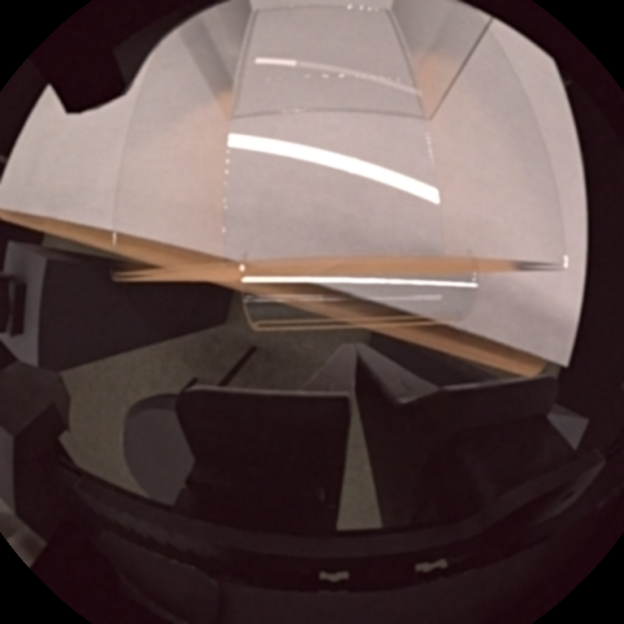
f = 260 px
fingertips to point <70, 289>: 324 millimetres.
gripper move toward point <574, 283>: 218 millimetres to the right, 28 millimetres up, 67 millimetres forward.
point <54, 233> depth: 187 millimetres.
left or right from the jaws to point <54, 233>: Left.
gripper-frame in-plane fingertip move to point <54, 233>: 315 millimetres to the left, 77 millimetres up.
